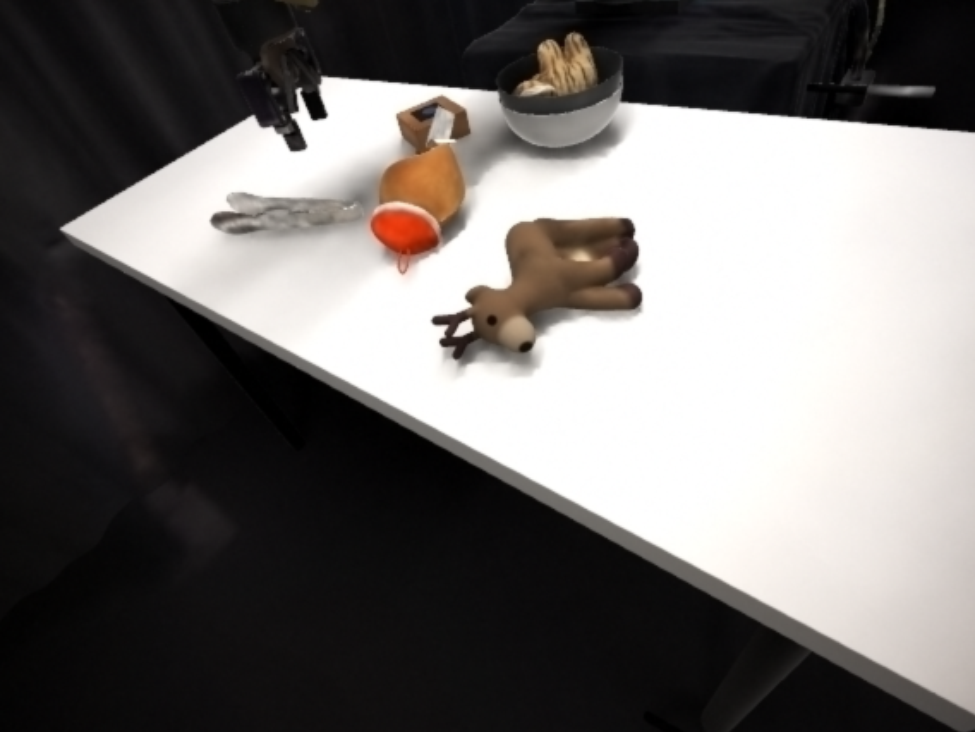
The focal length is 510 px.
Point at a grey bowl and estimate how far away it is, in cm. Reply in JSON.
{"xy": [558, 128], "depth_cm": 67.8}
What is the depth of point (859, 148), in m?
0.603
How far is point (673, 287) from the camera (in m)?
0.503
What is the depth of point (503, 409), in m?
0.441
